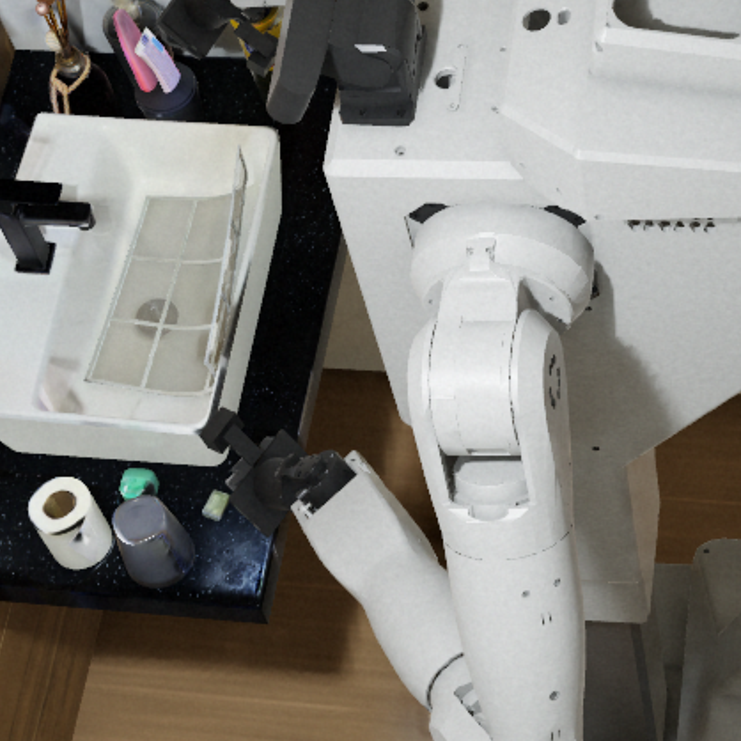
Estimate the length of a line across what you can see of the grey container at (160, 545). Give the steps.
Real span ≈ 7.8 cm
Opposite edges: (122, 556), (182, 526)
Span in the image = √((182 - 122)² + (556 - 526)²) = 67 px
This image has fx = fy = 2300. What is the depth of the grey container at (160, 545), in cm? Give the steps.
Distance from the camera = focal length × real span / span in the image = 2300 × 7.8 / 67 = 267.8 cm
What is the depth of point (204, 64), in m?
3.04
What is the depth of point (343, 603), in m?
3.58
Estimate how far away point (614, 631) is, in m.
2.72
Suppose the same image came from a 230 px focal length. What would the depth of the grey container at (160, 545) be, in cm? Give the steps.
Distance from the camera = focal length × real span / span in the image = 230 × 7.8 / 67 = 26.8 cm
